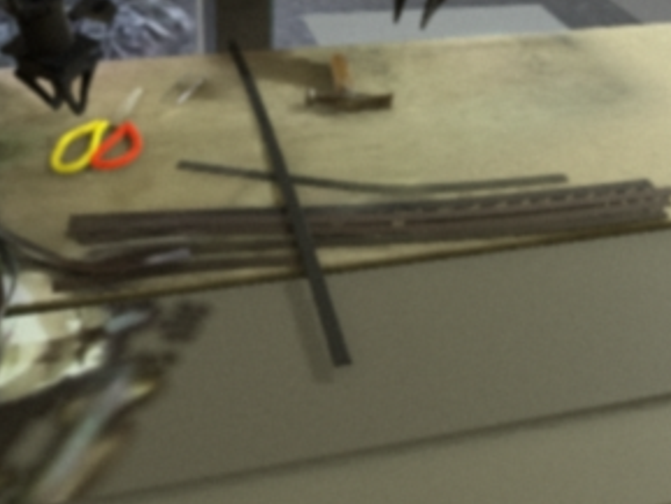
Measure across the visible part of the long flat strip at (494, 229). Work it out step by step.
Actual size ≈ 42.1 cm
Edges: (313, 245), (668, 215)
Apparent size = √((668 − 313)² + (245 − 215)²) = 356 px
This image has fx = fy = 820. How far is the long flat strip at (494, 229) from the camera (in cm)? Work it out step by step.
Depth = focal length × actual size / apparent size = 820 × 42.1 / 356 = 97.0 cm
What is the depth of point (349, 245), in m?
0.892
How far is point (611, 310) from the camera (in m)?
0.842
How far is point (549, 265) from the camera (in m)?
0.898
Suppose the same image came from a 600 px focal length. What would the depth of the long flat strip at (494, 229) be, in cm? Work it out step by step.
Depth = focal length × actual size / apparent size = 600 × 42.1 / 356 = 71.0 cm
